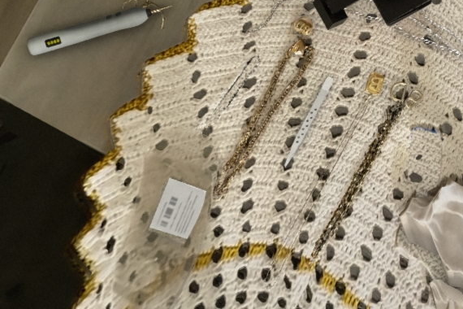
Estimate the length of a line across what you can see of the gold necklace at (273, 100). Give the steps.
Physical size ≈ 23.8 cm
Edge pixels: (220, 195), (305, 45)
Size in the image = √((305 − 220)² + (195 − 45)²) = 172 px
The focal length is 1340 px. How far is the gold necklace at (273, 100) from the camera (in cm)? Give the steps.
Distance = focal length × physical size / size in the image = 1340 × 23.8 / 172 = 185.4 cm
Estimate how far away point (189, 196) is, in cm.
183.7
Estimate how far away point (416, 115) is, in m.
1.85
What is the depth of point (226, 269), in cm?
181.5
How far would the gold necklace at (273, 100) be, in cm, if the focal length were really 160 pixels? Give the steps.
Distance = focal length × physical size / size in the image = 160 × 23.8 / 172 = 22.1 cm
